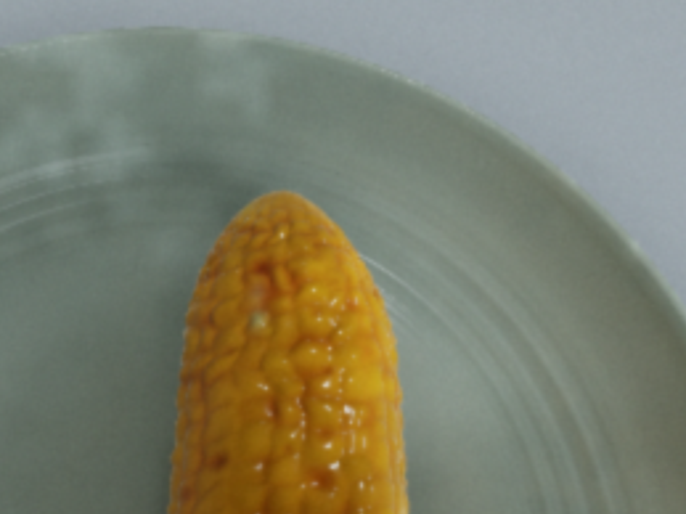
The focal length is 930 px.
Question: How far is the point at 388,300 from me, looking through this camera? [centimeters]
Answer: 18.4

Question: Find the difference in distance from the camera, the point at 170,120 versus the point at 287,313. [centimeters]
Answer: 4.8

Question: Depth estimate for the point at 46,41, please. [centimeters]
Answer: 17.5

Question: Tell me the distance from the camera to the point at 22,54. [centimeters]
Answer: 17.4

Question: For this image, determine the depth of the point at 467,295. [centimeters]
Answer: 18.3

